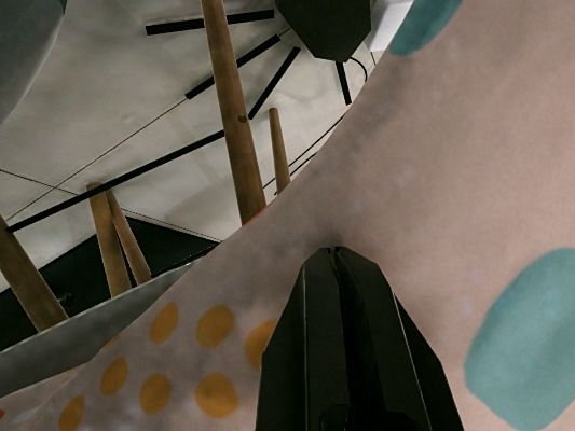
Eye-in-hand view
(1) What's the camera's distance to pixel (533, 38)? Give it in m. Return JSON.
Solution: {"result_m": 0.106}
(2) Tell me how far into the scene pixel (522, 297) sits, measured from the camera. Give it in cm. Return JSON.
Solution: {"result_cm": 11.4}
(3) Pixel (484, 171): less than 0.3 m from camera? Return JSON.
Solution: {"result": true}
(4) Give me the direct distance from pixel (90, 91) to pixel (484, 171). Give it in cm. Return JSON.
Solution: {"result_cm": 61.4}
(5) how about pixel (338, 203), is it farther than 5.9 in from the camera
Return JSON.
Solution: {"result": false}
